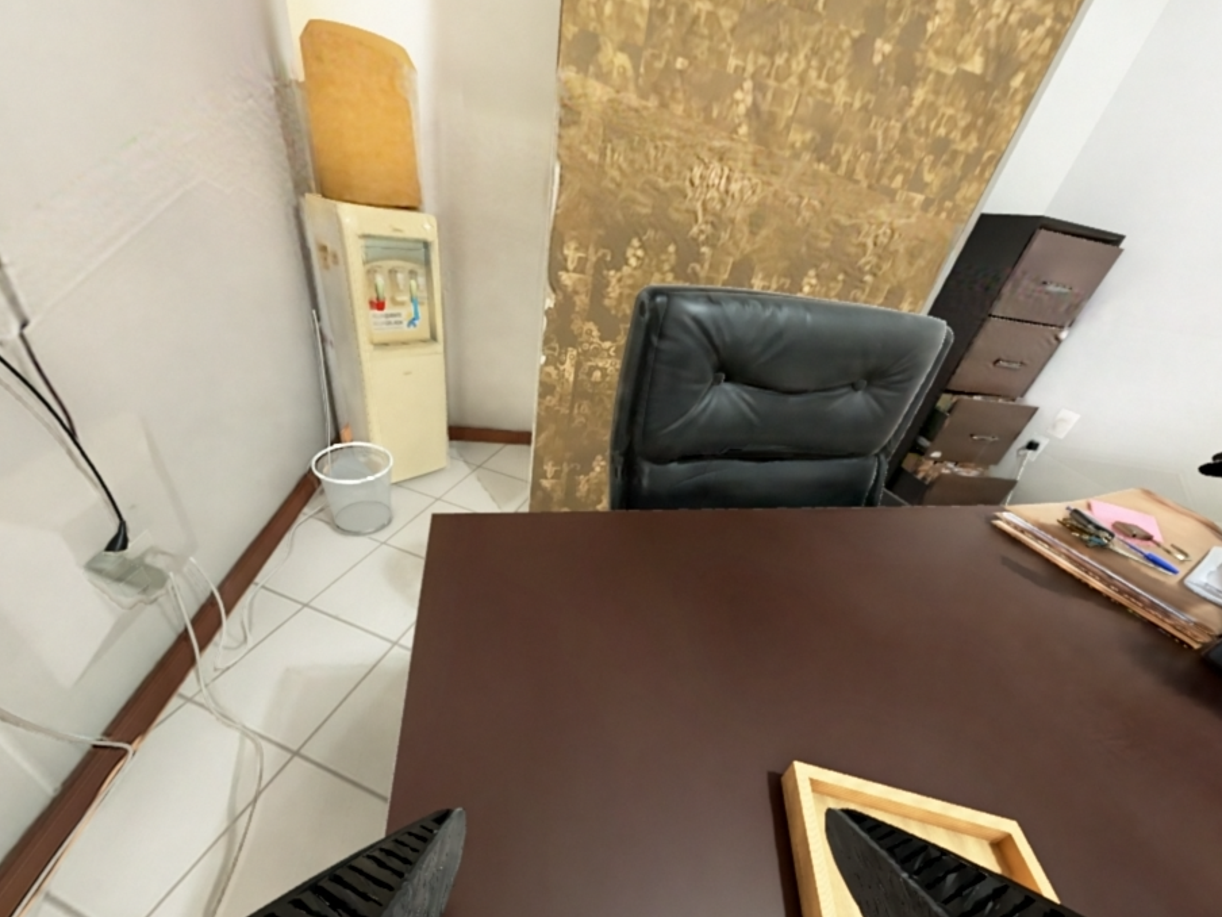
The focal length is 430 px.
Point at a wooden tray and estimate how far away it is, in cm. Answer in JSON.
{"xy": [850, 785], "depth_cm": 29.7}
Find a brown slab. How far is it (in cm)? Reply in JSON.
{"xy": [1213, 637], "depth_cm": 51.0}
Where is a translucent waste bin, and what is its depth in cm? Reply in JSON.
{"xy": [364, 495], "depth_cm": 145.1}
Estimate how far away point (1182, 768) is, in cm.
37.8
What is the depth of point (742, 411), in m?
0.608
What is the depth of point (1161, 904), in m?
0.289
